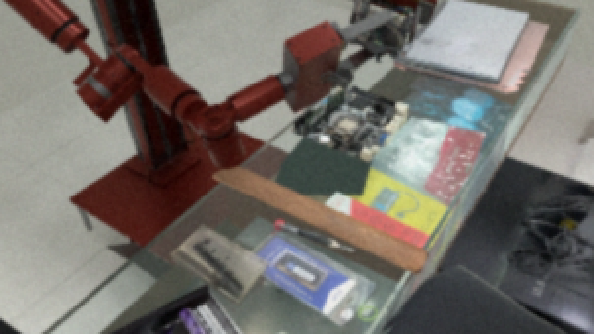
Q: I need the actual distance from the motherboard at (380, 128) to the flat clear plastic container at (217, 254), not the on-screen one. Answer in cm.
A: 39.9cm.
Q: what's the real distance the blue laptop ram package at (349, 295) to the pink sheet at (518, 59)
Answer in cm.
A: 76.6cm.
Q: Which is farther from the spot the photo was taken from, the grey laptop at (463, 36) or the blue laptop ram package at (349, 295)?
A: The grey laptop.
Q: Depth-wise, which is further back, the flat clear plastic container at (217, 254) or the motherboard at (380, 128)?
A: The motherboard.
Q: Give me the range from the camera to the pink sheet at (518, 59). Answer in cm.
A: 117.5cm.
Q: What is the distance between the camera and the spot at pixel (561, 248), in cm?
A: 88.8cm.
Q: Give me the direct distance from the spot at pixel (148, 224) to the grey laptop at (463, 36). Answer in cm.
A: 99.4cm.
